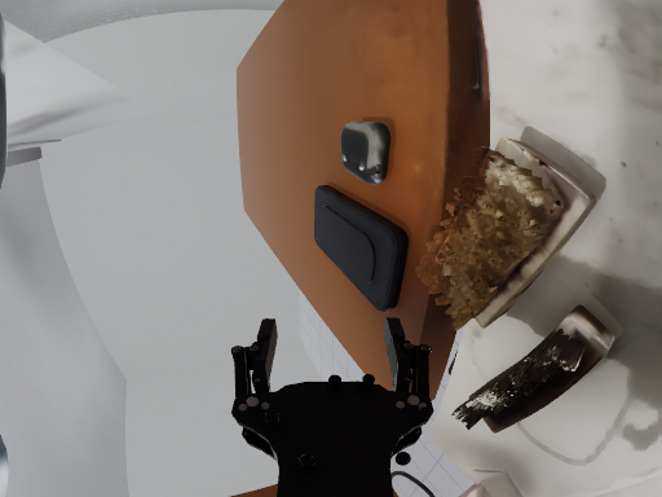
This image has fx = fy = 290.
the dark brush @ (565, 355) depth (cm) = 9.2
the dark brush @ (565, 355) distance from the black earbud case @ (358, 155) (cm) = 20.7
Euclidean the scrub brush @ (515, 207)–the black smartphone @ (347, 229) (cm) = 19.0
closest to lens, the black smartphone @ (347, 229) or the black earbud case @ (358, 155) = black earbud case
